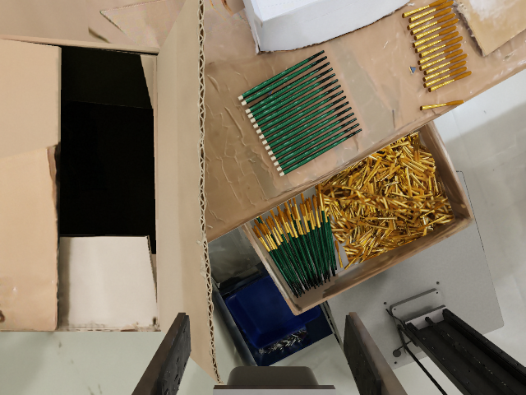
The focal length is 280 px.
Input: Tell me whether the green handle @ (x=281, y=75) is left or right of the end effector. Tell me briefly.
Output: The answer is right.
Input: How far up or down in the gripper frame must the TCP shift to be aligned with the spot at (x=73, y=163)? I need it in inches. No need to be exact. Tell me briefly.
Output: The gripper should go 3 inches up.
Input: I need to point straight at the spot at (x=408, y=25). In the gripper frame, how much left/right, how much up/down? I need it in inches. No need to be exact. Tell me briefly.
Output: Move 8 inches right and 10 inches up.
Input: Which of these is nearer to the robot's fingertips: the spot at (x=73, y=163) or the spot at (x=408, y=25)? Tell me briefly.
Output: Pretty sure it's the spot at (x=73, y=163).
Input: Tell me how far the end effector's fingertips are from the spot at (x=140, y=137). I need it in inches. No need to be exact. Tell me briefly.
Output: Approximately 13 inches.
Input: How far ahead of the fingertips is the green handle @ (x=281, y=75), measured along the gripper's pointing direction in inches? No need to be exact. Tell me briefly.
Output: Approximately 11 inches.
